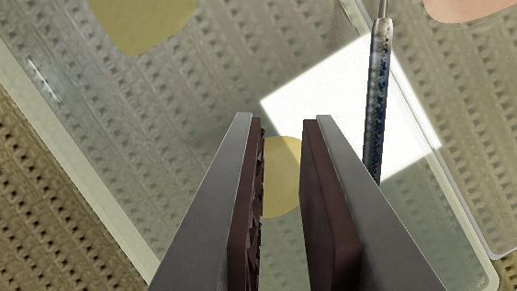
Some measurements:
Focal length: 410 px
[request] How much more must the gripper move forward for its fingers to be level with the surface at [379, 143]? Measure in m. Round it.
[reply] 0.02 metres
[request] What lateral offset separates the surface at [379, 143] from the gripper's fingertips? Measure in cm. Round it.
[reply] right by 3 centimetres
